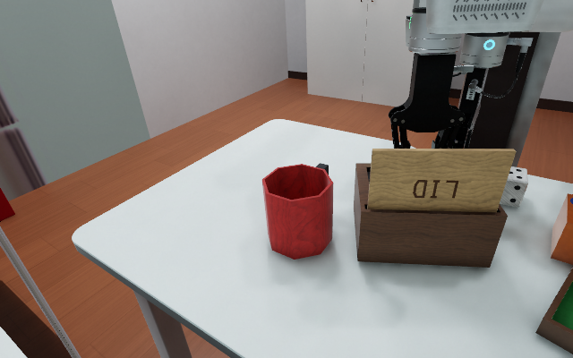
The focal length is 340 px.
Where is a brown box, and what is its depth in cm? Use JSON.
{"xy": [483, 237], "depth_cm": 41.9}
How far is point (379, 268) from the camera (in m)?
0.454
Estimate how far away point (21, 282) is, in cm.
148.1
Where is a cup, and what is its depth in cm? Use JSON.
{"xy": [291, 197], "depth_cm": 52.8}
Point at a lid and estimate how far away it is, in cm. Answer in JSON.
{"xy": [430, 185], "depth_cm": 39.9}
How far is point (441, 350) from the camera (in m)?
0.352
